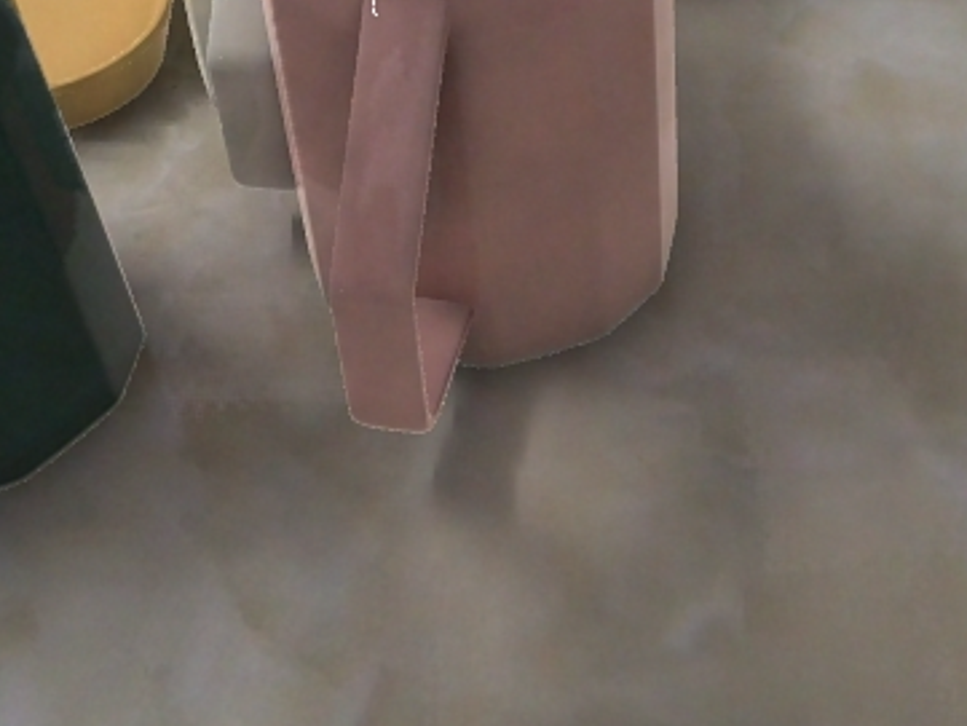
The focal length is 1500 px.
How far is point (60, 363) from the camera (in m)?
0.288
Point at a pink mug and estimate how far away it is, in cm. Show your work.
Pixel: (429, 245)
Edge pixels: (286, 133), (674, 125)
Span in pixels = √((674 − 286)² + (133 − 125)²) = 388 px
Real span ≈ 7.6 cm
Depth = focal length × real span / span in pixels = 1500 × 7.6 / 388 = 29.4 cm
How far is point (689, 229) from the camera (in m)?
0.336
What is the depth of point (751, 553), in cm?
27.5
